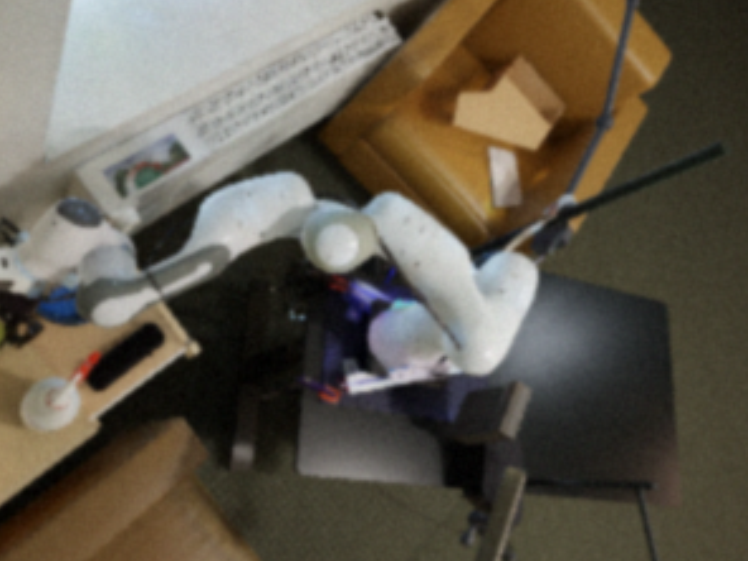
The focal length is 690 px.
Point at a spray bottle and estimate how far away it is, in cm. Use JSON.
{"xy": [39, 415], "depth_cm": 112.1}
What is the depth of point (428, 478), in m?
1.608
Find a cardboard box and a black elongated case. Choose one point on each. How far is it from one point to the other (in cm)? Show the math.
Cardboard box: at (494, 112), depth ≈ 220.8 cm
Black elongated case: at (102, 367), depth ≈ 134.8 cm
Gap in the image plane ≈ 121.9 cm
Depth gap = 220.8 − 134.8 = 86.0 cm
Straight-line distance = √(gap in the image plane² + depth gap²) = √(121.9² + 86.0²) = 149.2 cm
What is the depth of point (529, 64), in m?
2.337
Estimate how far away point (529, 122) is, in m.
2.270
